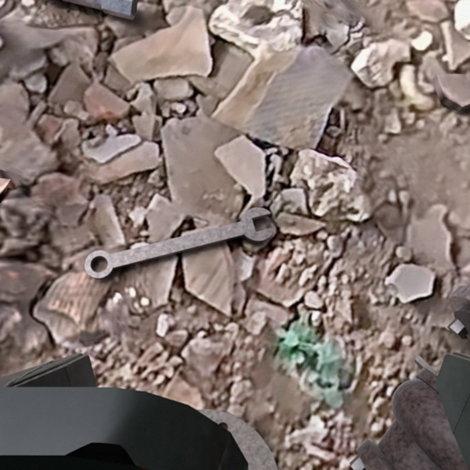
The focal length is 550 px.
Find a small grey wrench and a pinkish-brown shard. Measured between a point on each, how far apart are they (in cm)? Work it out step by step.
Small grey wrench: pixel (172, 246), depth: about 34.7 cm
Pinkish-brown shard: pixel (454, 92), depth: about 39.8 cm
Difference in the image plane: about 22.9 cm
Depth difference = 39.8 - 34.7 = 5.1 cm
Total distance = sqrt(difference in the image plane^2 + depth difference^2) = sqrt(22.9^2 + 5.1^2) = 23.5 cm
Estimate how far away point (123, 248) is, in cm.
35.3
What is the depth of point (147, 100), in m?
0.391
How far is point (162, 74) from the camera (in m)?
0.399
